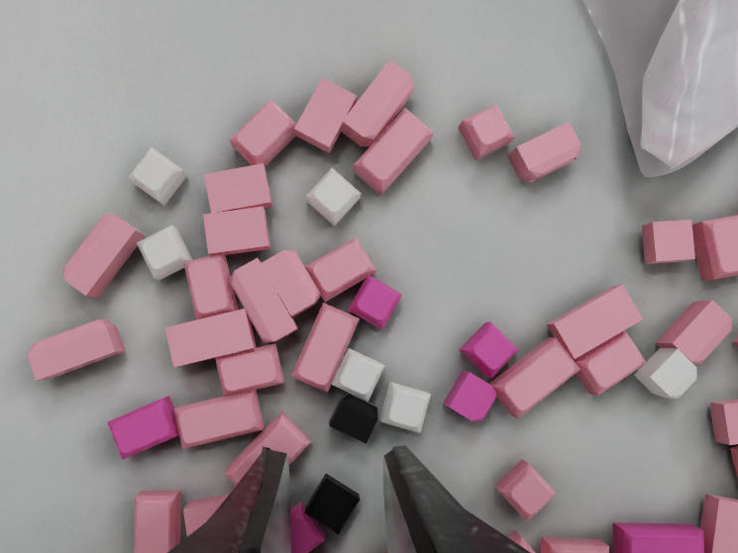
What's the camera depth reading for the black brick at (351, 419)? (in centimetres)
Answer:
Around 15 cm
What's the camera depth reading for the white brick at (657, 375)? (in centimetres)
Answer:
Around 15 cm
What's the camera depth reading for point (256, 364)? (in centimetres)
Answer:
Around 15 cm
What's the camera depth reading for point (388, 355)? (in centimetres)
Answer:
Around 16 cm
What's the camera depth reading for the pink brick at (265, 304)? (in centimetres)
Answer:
Around 15 cm
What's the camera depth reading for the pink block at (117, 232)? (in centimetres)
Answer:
Around 15 cm
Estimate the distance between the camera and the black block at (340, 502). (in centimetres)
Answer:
Around 15 cm
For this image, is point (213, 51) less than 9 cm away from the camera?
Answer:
No
